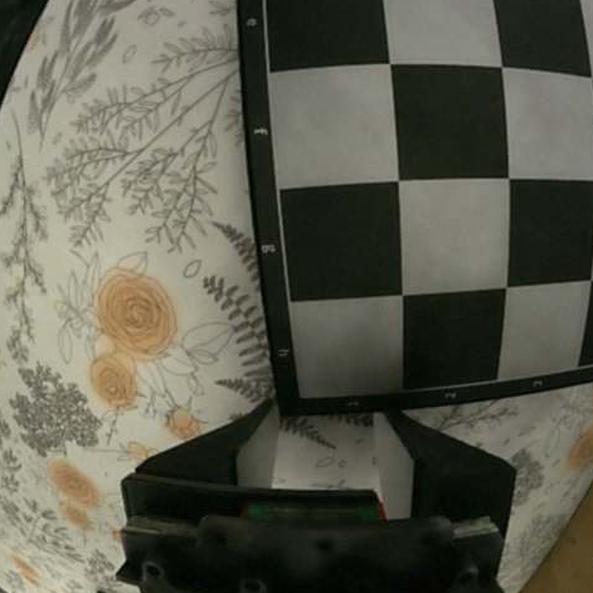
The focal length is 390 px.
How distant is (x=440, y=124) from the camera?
0.331 ft

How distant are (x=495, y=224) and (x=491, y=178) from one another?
0.049 feet

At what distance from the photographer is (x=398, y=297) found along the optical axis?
0.12 metres

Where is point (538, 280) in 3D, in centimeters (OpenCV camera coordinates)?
(8.1, -0.5, 11.2)

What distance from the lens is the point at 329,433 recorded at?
0.541ft

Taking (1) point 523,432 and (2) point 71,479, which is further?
(2) point 71,479

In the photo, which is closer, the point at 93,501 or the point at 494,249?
the point at 494,249

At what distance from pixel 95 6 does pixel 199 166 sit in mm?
90

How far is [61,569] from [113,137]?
0.39 m

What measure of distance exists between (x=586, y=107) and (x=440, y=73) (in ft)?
0.17

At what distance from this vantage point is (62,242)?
149 millimetres

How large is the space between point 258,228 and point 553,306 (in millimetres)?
105

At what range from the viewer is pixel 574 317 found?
11.5cm

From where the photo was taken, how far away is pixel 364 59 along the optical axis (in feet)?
0.32

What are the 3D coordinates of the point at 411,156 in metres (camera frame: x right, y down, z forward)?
(0.033, -0.041, 0.105)

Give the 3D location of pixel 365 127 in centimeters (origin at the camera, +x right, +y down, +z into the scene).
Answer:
(2.0, -4.9, 10.4)

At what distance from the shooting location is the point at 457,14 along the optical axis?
0.289 ft

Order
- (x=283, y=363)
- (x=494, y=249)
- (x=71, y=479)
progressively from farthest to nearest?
1. (x=71, y=479)
2. (x=283, y=363)
3. (x=494, y=249)

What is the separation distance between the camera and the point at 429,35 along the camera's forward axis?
0.09 m

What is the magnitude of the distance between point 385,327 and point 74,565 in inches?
14.14

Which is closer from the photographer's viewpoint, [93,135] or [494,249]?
[494,249]

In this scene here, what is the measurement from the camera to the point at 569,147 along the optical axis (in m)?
0.10

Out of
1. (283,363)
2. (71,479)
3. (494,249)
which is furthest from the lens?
(71,479)
